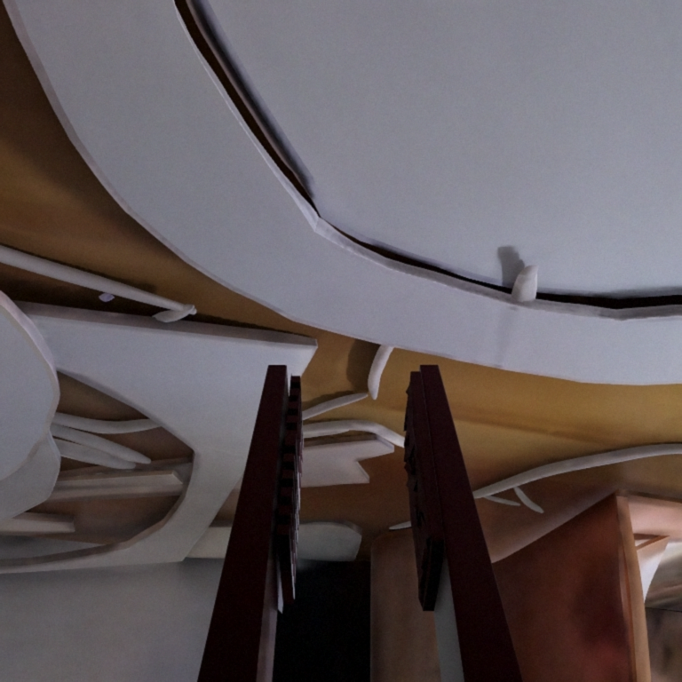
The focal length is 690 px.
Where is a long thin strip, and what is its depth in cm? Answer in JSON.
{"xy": [99, 284], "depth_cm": 20.4}
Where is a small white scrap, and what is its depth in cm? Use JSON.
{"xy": [526, 295], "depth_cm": 19.6}
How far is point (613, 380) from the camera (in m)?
0.23
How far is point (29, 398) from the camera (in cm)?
23.4
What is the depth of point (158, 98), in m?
0.14
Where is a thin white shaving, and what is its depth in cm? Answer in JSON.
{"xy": [368, 425], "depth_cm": 28.4}
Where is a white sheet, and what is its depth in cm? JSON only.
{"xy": [138, 352], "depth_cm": 22.4}
